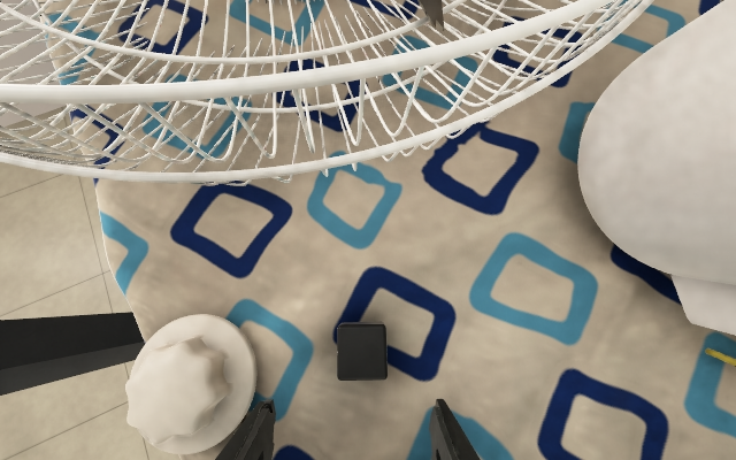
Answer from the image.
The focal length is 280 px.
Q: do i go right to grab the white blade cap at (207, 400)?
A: no
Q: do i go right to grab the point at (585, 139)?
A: yes
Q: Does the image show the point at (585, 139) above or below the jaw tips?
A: above
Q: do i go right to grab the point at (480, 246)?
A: yes
